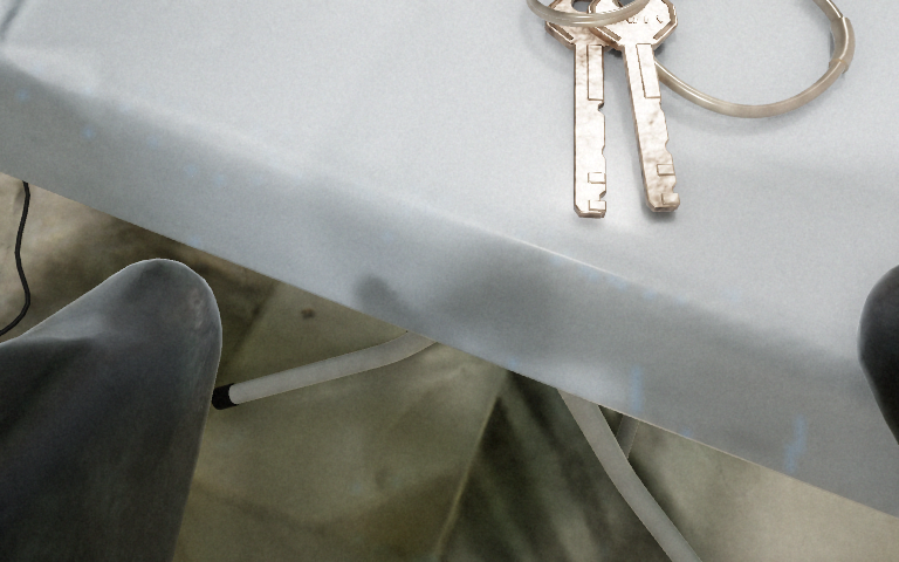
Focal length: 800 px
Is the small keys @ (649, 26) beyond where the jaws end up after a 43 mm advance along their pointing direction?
yes
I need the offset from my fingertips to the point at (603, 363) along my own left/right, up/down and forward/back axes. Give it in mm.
right 18, then down 38, then forward 42
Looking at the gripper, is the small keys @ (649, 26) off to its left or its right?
right
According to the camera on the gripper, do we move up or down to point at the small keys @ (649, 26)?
up
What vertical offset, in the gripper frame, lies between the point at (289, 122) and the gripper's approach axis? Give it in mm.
up 2
